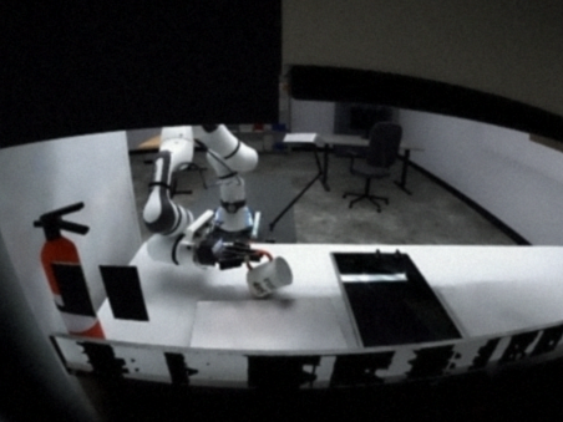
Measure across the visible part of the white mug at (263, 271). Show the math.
True size ≈ 11.7 cm
Edge pixels: (246, 279), (286, 262)
Apparent size = sqrt((286 - 246)^2 + (279 - 262)^2) = 43 px
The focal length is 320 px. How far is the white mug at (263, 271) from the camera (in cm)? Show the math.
Depth = focal length * true size / apparent size = 320 * 11.7 / 43 = 87.1 cm
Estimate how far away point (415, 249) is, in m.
1.120
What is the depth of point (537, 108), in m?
0.331
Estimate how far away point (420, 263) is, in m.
1.030
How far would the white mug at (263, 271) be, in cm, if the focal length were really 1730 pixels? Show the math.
Depth = focal length * true size / apparent size = 1730 * 11.7 / 43 = 470.7 cm
